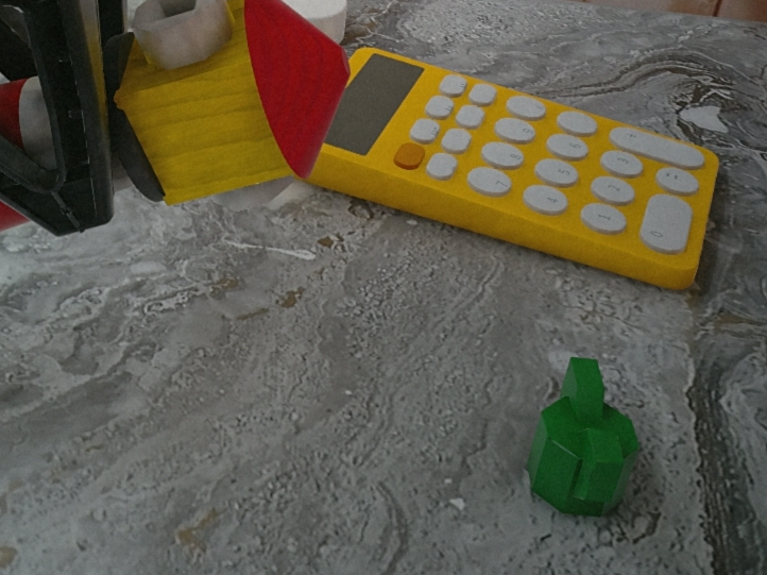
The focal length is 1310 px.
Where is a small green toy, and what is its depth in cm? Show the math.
Location: (582, 430)
Endpoints: (562, 513), (604, 387)
Size in pixels = √((604 - 562)² + (513 - 387)²) = 133 px
Real size ≈ 3.3 cm
Depth = focal length × real size / size in pixels = 1310 × 3.3 / 133 = 32.5 cm
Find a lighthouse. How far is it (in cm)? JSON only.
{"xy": [245, 80], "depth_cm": 25.0}
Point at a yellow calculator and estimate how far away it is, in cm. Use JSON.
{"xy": [604, 179], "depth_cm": 44.3}
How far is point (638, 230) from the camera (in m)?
0.423
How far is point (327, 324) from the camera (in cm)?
38.5
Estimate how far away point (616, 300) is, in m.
0.407
